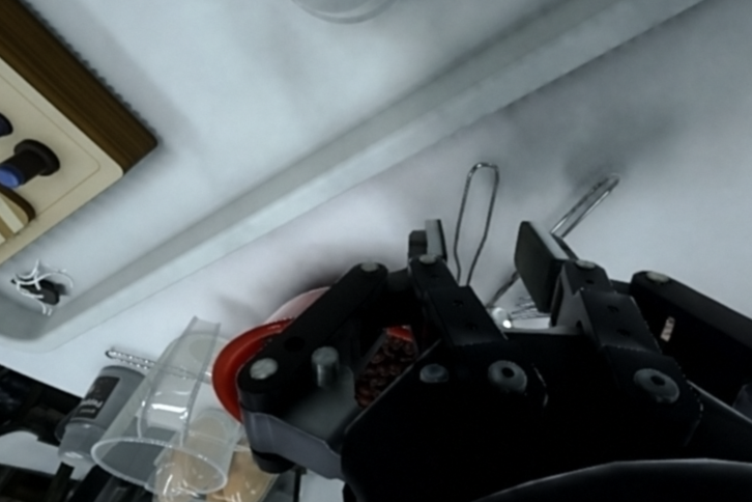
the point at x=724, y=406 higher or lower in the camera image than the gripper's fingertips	lower
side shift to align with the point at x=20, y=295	left by 0.30 metres
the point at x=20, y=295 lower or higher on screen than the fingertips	lower
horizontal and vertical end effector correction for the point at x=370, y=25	left by 0.05 metres; up by 0.08 metres
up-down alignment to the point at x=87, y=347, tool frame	down by 0.14 metres
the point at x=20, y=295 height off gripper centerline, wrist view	down by 0.08 metres
